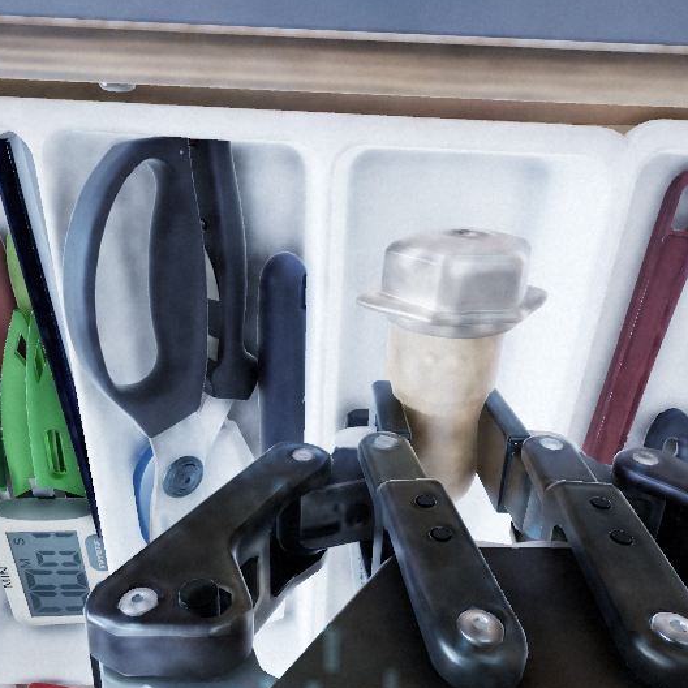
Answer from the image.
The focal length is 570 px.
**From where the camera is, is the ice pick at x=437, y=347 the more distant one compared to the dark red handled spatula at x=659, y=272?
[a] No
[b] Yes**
a

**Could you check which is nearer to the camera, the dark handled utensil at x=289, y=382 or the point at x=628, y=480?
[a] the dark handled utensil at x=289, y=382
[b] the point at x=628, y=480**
b

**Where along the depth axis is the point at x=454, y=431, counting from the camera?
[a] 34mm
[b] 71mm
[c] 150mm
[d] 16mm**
c

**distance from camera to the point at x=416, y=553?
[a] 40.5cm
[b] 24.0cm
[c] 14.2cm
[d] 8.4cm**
d

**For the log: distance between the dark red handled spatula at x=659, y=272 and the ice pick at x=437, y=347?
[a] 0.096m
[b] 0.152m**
b

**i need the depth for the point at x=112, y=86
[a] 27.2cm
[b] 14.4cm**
b

